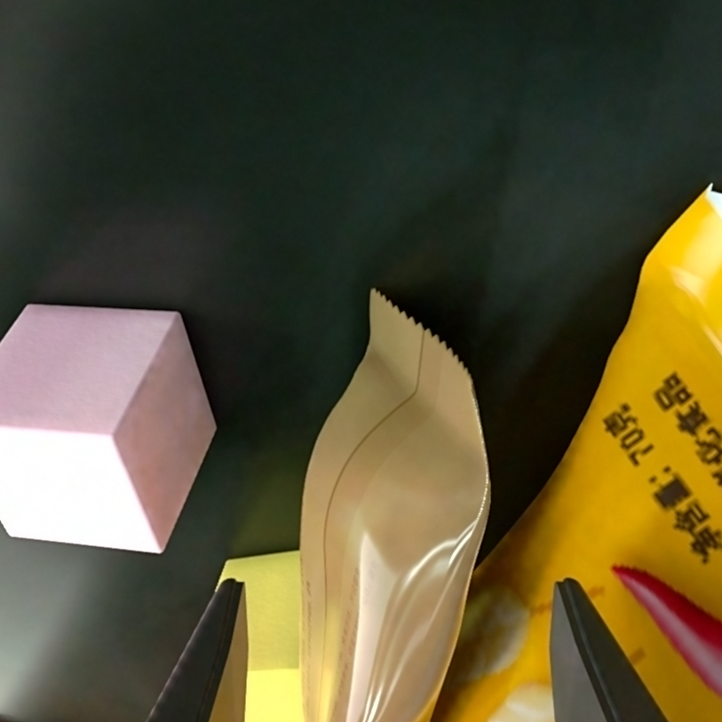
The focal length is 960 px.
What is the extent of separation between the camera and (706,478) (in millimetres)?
147

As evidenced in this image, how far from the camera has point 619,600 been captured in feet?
0.492

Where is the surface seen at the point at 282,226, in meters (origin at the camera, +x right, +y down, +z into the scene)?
(-0.014, -0.024, 0.172)

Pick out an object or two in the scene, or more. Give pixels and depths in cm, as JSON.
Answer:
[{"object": "brown long snack packet", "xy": [430, 463], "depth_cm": 15.0}, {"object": "pale pink block", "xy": [107, 384], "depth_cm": 17.8}]

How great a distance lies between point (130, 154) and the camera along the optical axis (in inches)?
6.63

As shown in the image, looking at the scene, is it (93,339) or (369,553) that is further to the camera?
(93,339)

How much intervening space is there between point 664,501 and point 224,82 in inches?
3.80

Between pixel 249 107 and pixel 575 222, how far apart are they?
0.187 feet

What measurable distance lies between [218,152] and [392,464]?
61mm

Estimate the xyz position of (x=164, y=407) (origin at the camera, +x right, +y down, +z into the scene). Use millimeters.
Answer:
(-38, 9, 188)

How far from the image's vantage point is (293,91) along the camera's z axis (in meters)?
0.153

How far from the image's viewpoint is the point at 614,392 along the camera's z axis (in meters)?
0.156

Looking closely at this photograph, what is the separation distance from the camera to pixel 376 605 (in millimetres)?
156

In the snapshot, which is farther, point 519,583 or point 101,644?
point 101,644

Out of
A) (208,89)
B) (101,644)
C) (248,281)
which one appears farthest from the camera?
(101,644)

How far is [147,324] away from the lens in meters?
0.190

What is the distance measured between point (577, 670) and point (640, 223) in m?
0.077

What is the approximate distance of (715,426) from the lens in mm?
149
